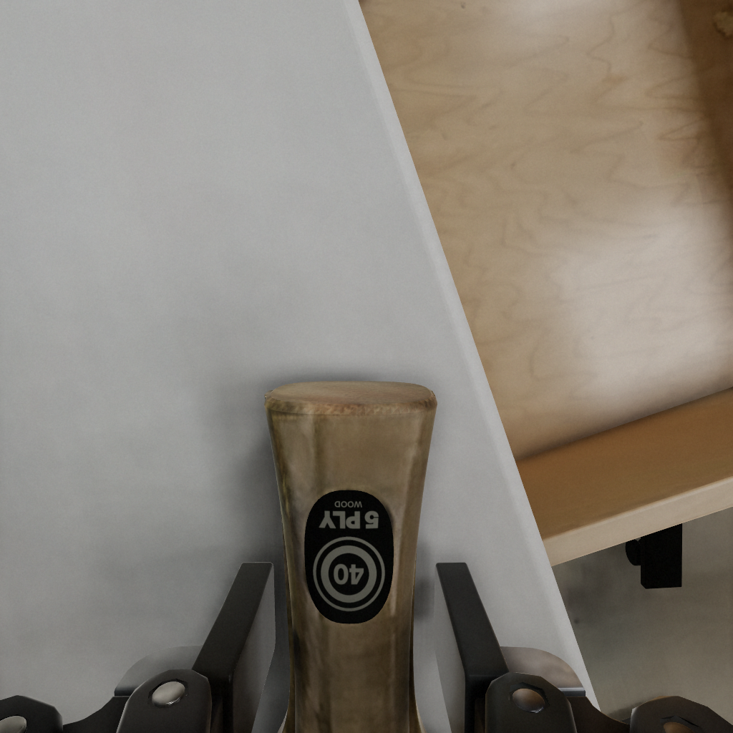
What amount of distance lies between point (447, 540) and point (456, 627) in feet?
0.12

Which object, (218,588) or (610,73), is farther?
(610,73)

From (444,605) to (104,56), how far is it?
0.461 feet

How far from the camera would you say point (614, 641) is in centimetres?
104.8

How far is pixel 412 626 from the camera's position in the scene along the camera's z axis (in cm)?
10.4

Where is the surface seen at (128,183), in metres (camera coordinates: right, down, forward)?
(-0.055, -0.042, 0.117)

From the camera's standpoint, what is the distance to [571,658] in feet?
0.43

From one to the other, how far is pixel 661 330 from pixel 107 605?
0.952 ft

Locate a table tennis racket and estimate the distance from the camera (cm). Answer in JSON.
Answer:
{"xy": [363, 426], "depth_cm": 8.8}

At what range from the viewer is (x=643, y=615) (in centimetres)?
104.1

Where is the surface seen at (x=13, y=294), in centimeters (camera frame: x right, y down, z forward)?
(-8.4, -1.7, 12.0)

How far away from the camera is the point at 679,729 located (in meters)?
0.07

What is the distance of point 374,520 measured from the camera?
9.0cm

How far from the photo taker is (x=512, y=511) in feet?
0.41

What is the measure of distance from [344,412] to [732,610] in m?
1.31

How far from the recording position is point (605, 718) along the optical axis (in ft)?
0.24

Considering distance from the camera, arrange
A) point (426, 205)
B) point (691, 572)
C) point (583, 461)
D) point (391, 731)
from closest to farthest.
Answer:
point (391, 731) → point (426, 205) → point (583, 461) → point (691, 572)

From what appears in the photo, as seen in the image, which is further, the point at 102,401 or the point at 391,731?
the point at 102,401
